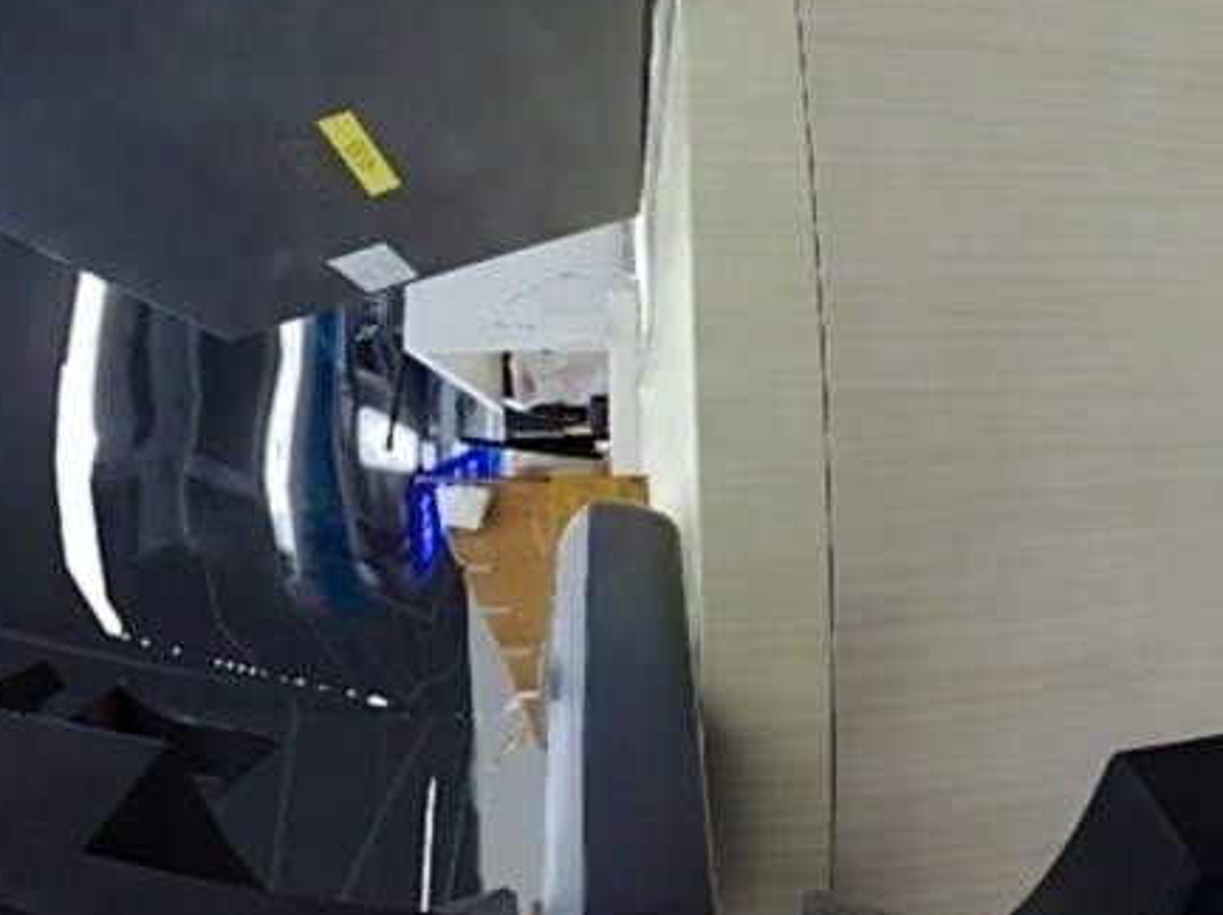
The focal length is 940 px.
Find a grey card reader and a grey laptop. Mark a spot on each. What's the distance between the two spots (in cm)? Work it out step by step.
Grey card reader: pixel (648, 769), depth ~ 14.6 cm
Grey laptop: pixel (399, 15), depth ~ 25.8 cm
Gap in the image plane ~ 18.4 cm
Depth gap = 25.8 - 14.6 = 11.2 cm
Total distance = sqrt(gap in the image plane**2 + depth gap**2) = sqrt(18.4**2 + 11.2**2) = 21.5 cm
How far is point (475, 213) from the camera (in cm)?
43.4
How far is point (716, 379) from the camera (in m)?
0.18
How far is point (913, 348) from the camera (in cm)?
17.8
